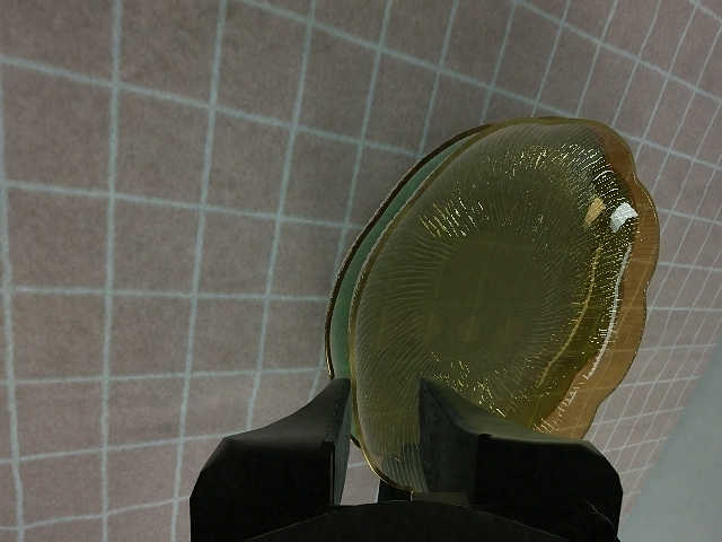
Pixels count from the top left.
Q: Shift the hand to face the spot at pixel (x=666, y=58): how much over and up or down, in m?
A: right by 0.217, up by 0.169
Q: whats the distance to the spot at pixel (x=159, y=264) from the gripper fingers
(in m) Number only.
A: 0.135
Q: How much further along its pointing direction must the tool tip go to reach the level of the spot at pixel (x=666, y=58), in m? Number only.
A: 0.190
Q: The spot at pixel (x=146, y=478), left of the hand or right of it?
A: left
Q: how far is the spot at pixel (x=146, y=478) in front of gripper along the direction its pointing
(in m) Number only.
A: 0.087
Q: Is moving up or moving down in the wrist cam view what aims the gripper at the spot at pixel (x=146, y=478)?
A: down
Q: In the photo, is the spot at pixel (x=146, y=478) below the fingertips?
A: yes
